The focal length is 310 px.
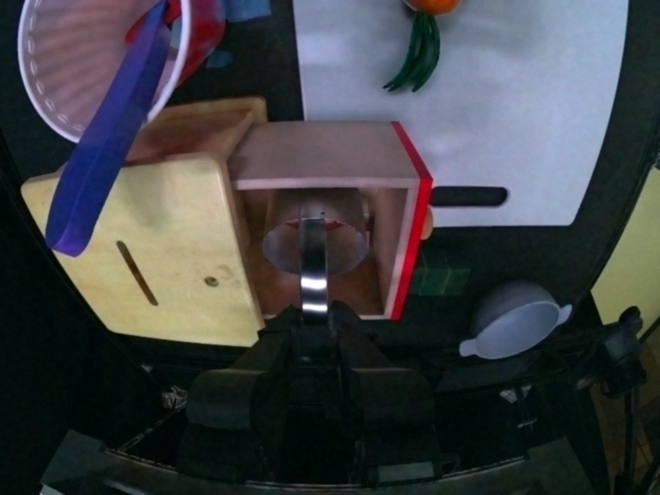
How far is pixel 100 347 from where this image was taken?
1.279ft

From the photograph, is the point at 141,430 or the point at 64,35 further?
the point at 141,430

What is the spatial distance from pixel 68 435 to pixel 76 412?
0.423 m

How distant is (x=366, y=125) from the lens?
198mm

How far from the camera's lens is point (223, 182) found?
13.0 cm

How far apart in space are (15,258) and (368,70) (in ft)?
1.427

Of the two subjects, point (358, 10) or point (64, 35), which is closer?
point (64, 35)

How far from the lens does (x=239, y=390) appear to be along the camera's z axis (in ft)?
0.243

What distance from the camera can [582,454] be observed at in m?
0.422

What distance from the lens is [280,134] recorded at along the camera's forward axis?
186mm

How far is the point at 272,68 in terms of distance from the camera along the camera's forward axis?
18.9 centimetres

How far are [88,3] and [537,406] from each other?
89.7 centimetres

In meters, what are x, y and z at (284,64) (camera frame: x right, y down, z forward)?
(-0.031, -0.126, 0.187)

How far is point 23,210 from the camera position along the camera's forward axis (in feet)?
0.780

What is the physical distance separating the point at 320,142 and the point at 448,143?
0.109m

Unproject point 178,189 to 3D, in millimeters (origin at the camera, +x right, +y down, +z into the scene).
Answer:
(-70, -27, 130)

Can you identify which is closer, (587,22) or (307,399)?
(587,22)

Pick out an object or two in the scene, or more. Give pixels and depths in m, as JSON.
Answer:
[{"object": "orange toy carrot", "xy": [433, 9], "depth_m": 0.130}, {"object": "blue grey bowl", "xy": [525, 304], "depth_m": 0.281}, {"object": "green block", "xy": [434, 267], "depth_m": 0.268}, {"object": "blue utensil", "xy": [88, 170], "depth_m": 0.083}, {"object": "round metal cookie cutter", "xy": [279, 246], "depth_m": 0.184}]
